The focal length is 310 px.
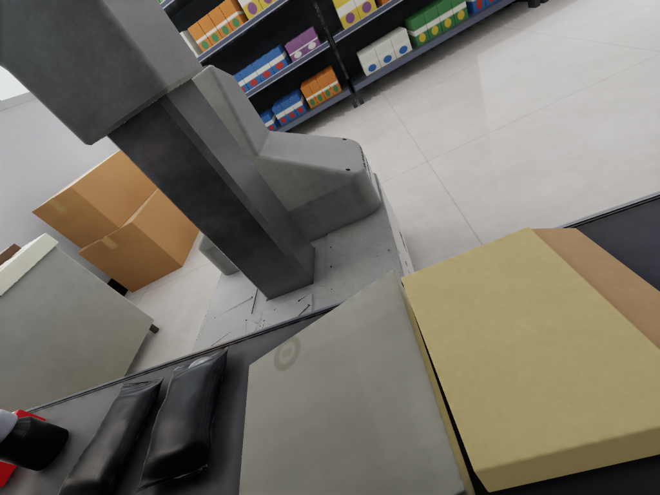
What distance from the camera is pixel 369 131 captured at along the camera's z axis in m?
1.76

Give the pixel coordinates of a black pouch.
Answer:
(185, 398)

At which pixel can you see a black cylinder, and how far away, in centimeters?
(19, 437), 32.0 centimeters

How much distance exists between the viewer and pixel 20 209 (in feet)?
4.89

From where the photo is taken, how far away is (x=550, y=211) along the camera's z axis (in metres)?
0.79

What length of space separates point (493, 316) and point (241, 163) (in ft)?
1.61

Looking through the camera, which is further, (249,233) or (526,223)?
(526,223)

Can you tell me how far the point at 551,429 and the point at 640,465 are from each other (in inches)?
2.08

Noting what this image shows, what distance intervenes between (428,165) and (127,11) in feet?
3.46

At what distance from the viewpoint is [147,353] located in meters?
1.24

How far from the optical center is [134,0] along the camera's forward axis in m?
0.40

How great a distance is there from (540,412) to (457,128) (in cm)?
137.5

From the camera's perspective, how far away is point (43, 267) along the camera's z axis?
1.00m

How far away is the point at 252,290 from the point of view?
0.74m

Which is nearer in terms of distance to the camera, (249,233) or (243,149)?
(249,233)

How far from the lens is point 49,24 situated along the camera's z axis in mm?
352

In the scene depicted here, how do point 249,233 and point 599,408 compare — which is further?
point 249,233

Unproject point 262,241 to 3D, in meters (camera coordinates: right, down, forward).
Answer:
(-0.127, -0.012, 0.577)

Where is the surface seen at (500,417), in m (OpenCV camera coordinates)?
(0.083, 0.083, 0.149)
